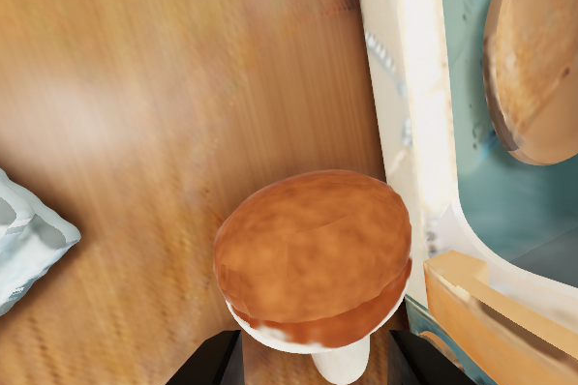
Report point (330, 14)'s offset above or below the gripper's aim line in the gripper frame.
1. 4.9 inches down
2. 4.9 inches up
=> 2. 4.9 inches up
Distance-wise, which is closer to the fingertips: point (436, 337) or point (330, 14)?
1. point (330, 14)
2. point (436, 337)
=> 2. point (436, 337)
